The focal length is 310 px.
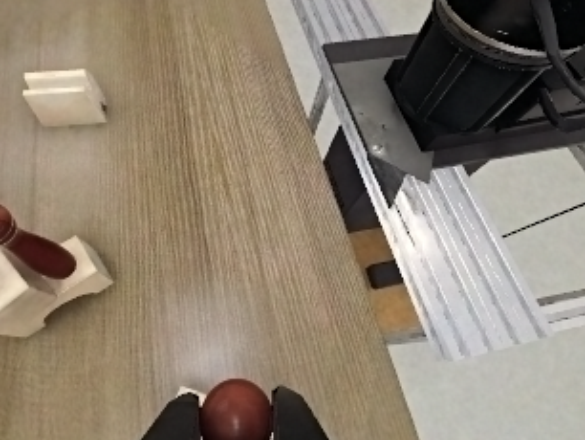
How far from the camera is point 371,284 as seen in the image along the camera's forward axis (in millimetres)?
811

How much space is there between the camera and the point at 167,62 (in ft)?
0.956

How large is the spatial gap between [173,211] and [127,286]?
0.212 ft

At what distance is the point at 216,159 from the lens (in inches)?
10.04

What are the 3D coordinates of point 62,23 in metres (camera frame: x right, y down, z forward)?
(-0.234, -0.197, 0.290)

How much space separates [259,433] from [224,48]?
1.068ft

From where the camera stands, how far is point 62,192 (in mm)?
217

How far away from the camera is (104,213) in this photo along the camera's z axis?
0.216 meters

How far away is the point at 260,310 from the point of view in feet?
0.688

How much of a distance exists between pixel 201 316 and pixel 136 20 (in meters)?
0.308

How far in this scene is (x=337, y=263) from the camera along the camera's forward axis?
0.774ft

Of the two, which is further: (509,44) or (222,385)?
(509,44)

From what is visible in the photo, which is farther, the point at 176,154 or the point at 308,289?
the point at 176,154

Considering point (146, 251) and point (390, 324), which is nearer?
point (146, 251)

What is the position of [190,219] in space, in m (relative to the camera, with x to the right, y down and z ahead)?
(-0.081, 0.000, 0.228)

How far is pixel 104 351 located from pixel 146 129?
0.180m

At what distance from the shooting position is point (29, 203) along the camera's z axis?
0.208 m
